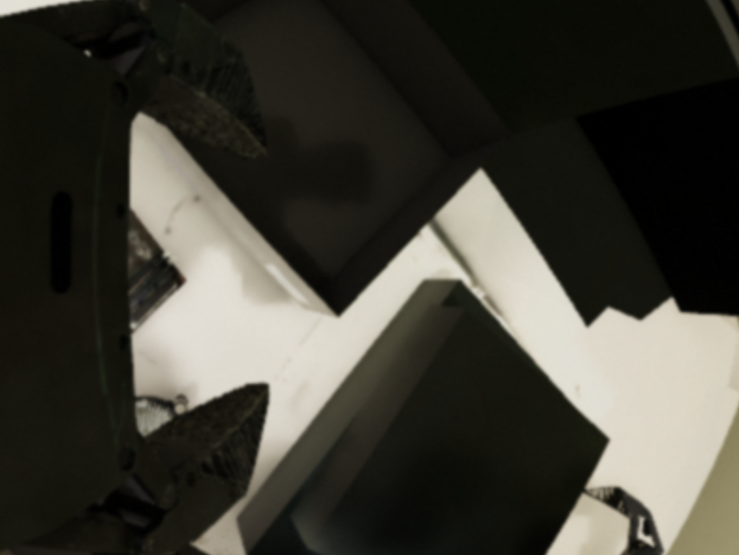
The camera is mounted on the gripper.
lens-to-surface at (542, 548) distance - 38.5 centimetres.
which nearer the surface at (495, 130) vs the surface at (207, 125) - The surface at (207, 125).
the surface at (200, 523) camera range - 11.0 centimetres.
the surface at (495, 130) distance from the surface at (542, 36) - 13.7 centimetres.
lens-to-surface at (715, 288) distance - 57.4 centimetres.
true distance the surface at (715, 288) to the surface at (542, 548) - 52.5 centimetres.
the surface at (542, 36) camera depth - 26.7 centimetres.
the surface at (617, 241) depth estimate - 60.7 centimetres.
